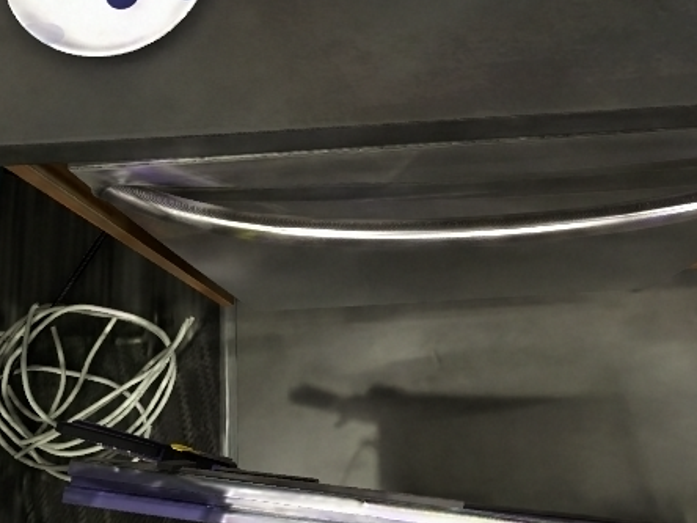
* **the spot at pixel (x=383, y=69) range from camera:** 50 cm
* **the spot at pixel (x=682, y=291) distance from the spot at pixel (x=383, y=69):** 98 cm
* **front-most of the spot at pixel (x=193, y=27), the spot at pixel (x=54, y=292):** the spot at pixel (x=193, y=27)
